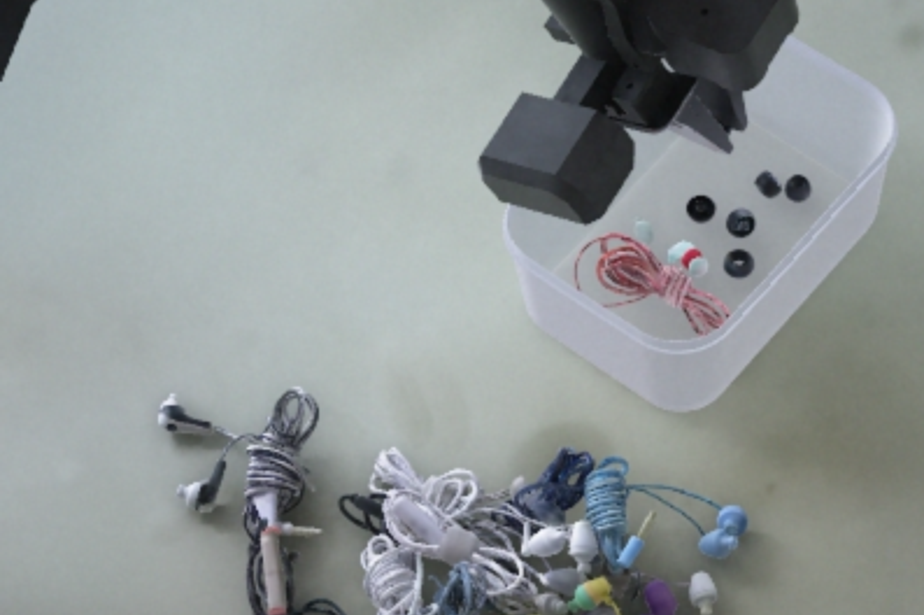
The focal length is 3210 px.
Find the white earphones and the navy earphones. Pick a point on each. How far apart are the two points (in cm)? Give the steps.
White earphones: at (422, 529), depth ≈ 135.4 cm
Navy earphones: at (552, 513), depth ≈ 136.4 cm
Offset across the image ≈ 5.5 cm
Depth offset = 136.4 - 135.4 = 1.0 cm
Straight-line distance = √(offset across the image² + depth offset²) = √(5.5² + 1.0²) = 5.6 cm
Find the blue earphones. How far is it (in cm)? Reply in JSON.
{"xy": [603, 504], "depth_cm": 136.2}
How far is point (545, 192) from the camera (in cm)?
131.3
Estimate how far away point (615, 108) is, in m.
1.342
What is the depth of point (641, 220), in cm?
146.8
